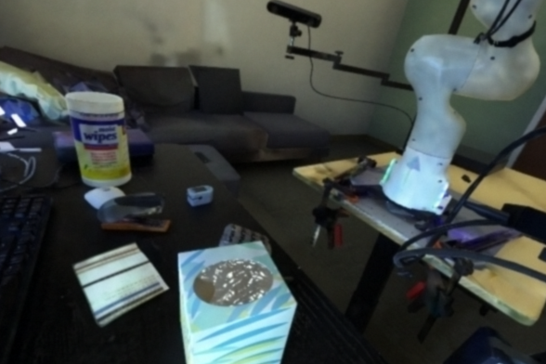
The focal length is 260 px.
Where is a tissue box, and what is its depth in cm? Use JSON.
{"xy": [254, 328], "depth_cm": 27.9}
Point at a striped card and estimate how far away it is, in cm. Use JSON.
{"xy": [134, 284], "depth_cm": 41.8}
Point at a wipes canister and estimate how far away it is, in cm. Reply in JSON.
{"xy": [103, 168], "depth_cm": 63.4}
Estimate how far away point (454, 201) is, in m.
0.759
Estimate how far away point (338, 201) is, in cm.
76.5
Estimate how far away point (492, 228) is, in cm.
73.0
